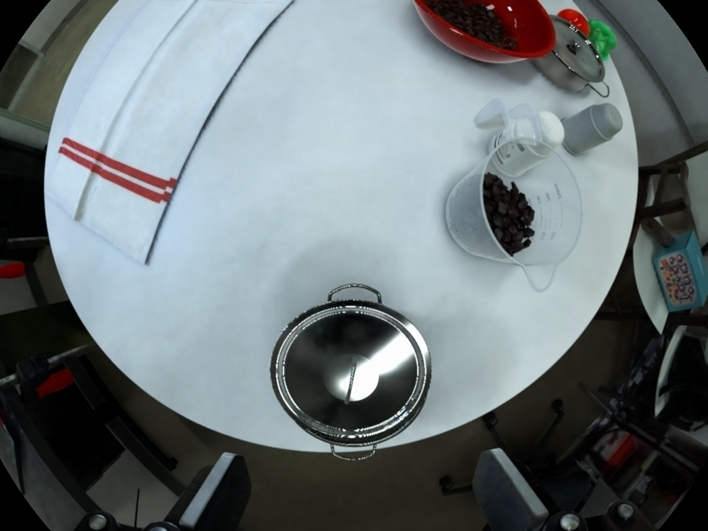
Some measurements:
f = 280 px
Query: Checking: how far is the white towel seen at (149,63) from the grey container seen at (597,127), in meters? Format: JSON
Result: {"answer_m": 0.490}
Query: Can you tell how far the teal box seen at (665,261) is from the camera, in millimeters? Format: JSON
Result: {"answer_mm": 518}
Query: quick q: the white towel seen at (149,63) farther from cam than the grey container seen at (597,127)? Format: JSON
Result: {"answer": true}
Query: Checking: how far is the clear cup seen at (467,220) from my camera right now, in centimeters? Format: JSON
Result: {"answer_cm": 16.6}
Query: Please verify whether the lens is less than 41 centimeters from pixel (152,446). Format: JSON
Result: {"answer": false}
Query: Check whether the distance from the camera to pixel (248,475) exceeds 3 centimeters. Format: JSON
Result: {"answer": true}
